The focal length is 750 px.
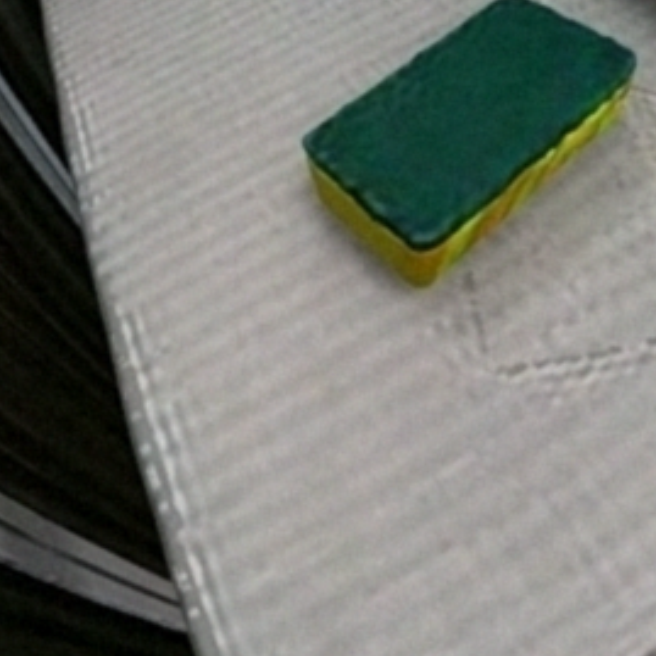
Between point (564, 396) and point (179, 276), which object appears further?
point (179, 276)

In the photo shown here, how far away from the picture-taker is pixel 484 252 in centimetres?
23.6

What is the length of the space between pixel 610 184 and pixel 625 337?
59 millimetres

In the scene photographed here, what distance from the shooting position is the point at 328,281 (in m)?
0.244

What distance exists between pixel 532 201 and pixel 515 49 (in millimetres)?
52

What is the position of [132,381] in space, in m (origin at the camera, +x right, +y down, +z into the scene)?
(-0.064, 0.019, 0.241)

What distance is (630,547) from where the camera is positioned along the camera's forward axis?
180mm

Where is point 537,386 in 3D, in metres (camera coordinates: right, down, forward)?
(0.060, 0.018, 0.209)

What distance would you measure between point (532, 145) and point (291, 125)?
0.108 metres

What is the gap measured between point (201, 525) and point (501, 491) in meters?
0.085

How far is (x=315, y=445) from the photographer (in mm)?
216

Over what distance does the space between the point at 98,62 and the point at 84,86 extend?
0.057 feet

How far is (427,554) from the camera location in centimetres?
19.3

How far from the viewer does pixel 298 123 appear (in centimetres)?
28.4

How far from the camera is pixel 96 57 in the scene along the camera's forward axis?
343 mm

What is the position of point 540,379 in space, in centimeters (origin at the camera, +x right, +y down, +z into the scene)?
(6.1, 1.6, 21.0)

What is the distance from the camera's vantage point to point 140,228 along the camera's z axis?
27.5 cm

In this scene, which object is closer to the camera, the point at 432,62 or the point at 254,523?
the point at 254,523

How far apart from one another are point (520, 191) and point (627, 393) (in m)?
0.073

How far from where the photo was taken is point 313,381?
227 mm

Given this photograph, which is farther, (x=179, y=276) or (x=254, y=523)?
(x=179, y=276)
